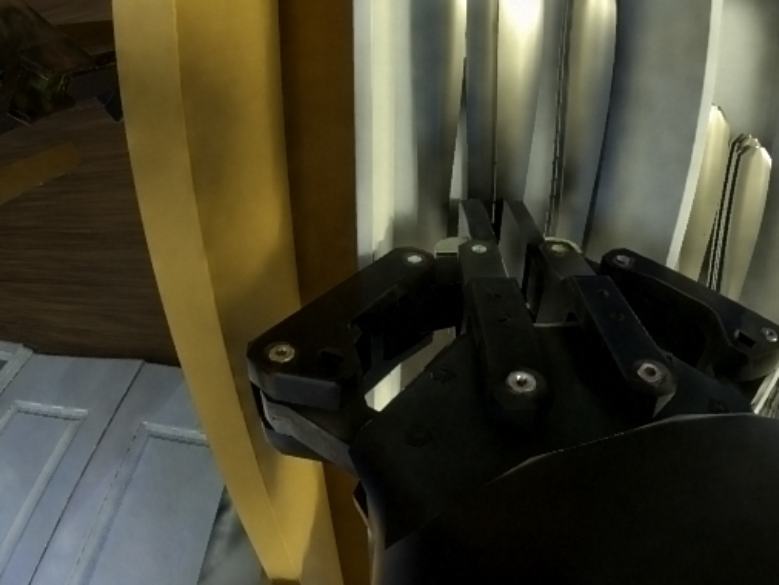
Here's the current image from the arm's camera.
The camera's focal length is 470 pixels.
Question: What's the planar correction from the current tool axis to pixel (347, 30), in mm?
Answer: left by 52 and up by 70

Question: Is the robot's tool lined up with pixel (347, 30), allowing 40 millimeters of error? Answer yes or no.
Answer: no

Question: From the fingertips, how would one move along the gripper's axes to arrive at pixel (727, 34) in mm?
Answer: right by 99, up by 83 and forward by 9

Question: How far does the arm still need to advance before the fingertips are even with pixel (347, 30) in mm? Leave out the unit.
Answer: 8

